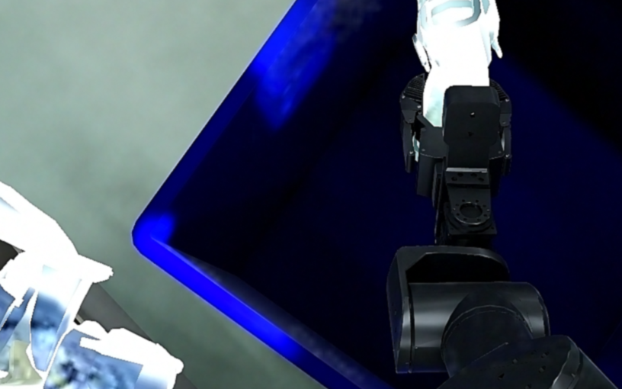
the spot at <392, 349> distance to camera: 1.47 m
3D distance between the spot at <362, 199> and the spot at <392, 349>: 0.18 m
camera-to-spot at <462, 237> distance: 1.11 m
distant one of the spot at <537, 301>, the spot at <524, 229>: The spot at <524, 229>
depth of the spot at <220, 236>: 1.36 m
